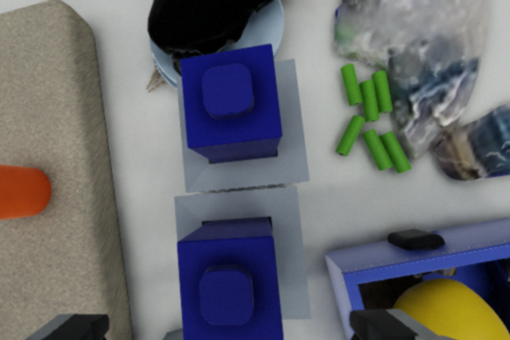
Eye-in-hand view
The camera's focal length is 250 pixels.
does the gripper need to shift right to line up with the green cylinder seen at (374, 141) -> yep
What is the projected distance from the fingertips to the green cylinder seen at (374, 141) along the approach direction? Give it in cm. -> about 14.9 cm
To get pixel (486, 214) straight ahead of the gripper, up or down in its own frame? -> up
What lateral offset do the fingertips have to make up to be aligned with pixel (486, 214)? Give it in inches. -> right 9.5 in
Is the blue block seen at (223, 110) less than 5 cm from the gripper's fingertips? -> nope
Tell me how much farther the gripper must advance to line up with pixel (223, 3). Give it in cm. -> about 11.6 cm
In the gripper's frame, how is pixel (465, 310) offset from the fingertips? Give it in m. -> right 0.155 m, then down 0.031 m, then forward 0.083 m
